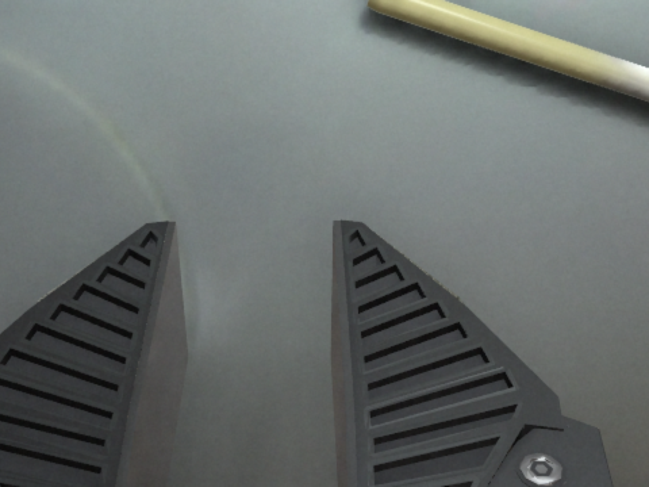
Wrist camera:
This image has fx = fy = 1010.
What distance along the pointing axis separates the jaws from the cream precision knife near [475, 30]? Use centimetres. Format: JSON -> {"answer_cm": 5.0}
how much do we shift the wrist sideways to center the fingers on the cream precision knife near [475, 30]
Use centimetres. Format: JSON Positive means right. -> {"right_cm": 3.9}
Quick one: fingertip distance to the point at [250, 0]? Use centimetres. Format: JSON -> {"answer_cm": 6.2}
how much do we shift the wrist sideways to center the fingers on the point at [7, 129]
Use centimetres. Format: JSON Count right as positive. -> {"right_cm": -4.8}
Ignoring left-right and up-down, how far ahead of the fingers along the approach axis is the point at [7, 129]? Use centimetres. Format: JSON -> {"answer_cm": 4.2}
